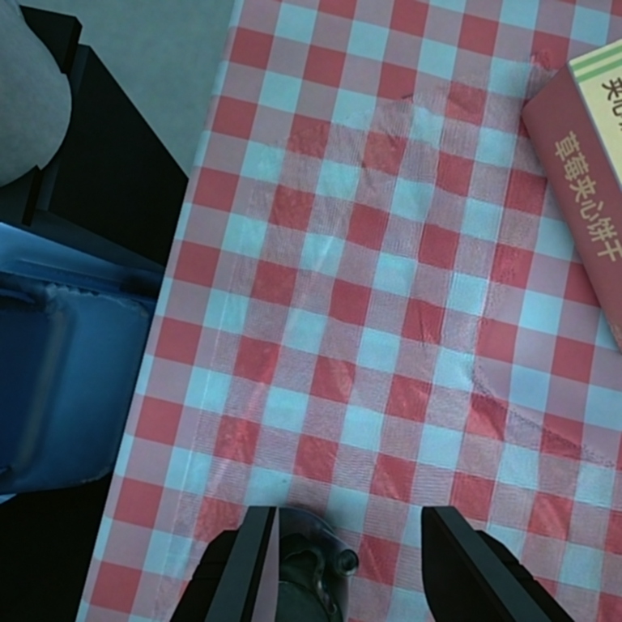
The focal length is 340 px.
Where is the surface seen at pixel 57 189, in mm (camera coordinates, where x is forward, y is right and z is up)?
(275, -203, 98)

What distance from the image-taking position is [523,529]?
10.21 inches

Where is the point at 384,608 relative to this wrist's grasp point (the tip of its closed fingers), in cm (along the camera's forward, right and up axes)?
(17.7, 4.5, -16.4)

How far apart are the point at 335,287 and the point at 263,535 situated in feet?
0.695

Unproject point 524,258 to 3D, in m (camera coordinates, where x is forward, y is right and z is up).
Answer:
(0.273, 0.170, 0.042)

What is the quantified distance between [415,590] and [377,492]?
0.249 ft

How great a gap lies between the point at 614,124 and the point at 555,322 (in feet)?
0.458

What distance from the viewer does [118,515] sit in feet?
0.834

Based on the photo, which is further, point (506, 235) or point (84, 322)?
point (84, 322)

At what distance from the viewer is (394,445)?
0.858ft

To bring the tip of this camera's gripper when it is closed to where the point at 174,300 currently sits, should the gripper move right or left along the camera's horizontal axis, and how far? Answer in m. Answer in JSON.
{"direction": "left", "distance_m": 0.115}

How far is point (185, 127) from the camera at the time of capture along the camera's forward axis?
101.6 cm

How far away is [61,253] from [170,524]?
56.8cm

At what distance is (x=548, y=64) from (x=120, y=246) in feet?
1.449

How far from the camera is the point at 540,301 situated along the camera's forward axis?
0.889 ft

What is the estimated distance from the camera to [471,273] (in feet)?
0.890

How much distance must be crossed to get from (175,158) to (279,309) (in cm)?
94.5

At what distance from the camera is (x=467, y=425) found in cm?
26.4

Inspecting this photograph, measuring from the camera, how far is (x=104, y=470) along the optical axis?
45.8 cm

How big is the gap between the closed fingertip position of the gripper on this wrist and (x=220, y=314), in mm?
211

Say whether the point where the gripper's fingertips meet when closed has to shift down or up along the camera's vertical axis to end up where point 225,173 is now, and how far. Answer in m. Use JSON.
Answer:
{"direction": "up", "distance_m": 0.165}

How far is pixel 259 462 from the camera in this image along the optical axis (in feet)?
0.848

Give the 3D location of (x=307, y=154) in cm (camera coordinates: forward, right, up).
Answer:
(27.5, -0.3, 12.5)

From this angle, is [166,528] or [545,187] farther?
[545,187]
